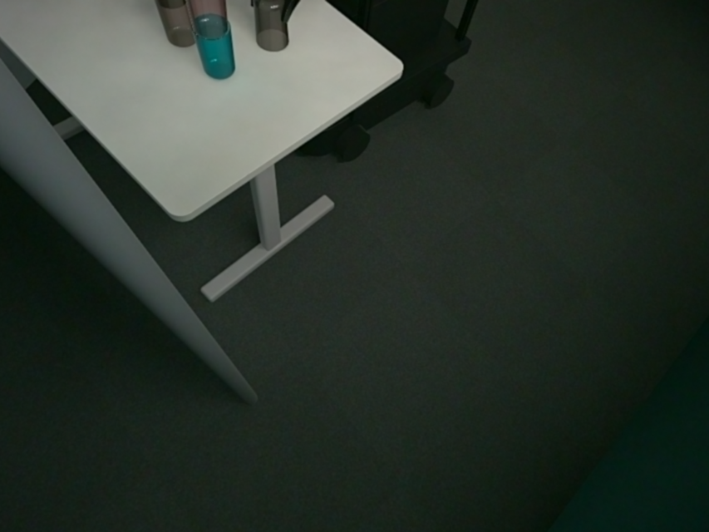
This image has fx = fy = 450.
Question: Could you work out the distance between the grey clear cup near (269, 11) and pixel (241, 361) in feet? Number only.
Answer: 3.2

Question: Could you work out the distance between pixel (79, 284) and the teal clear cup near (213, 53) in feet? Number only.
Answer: 3.3

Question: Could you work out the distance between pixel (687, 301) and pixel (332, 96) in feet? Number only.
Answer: 5.3

